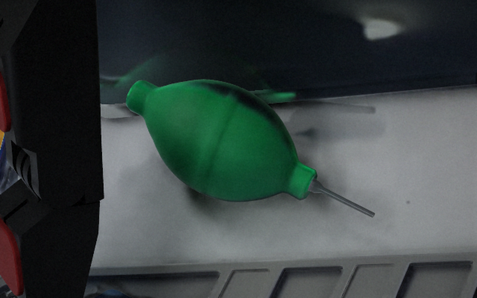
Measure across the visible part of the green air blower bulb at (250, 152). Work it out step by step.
Physical span ≈ 5.3 cm
Edge pixels: (207, 196), (282, 121)
Span in the image = sqrt((282 - 207)^2 + (196 - 121)^2) = 106 px
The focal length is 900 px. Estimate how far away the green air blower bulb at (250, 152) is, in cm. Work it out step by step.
Distance from the camera = focal length * physical span / span in the image = 900 * 5.3 / 106 = 45.0 cm
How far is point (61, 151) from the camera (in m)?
0.36
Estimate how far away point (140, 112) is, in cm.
47.3
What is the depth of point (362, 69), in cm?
49.5
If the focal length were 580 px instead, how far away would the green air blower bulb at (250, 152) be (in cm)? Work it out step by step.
Distance from the camera = focal length * physical span / span in the image = 580 * 5.3 / 106 = 29.0 cm
